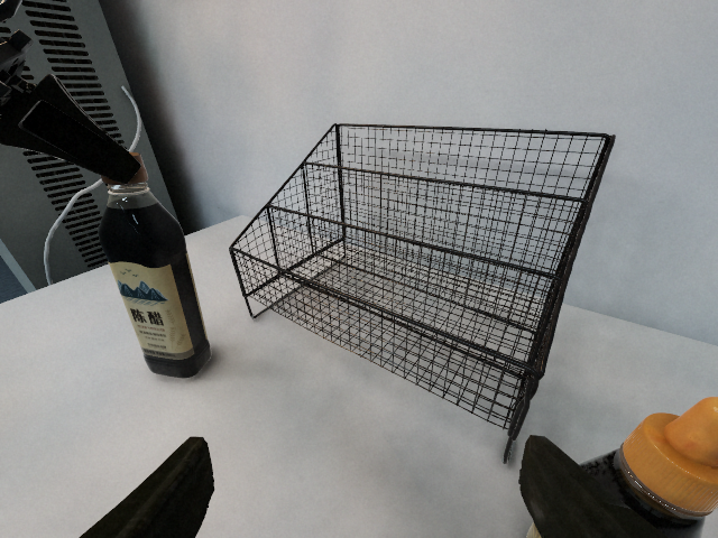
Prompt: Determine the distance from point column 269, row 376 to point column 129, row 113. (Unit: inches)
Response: approximately 29.4 in

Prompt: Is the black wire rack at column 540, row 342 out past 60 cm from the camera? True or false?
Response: false

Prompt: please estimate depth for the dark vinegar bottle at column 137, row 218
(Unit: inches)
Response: approximately 10.4 in

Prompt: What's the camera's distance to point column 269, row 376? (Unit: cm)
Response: approximately 35.2 cm

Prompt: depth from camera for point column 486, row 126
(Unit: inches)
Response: approximately 15.8 in

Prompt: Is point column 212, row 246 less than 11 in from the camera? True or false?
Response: false

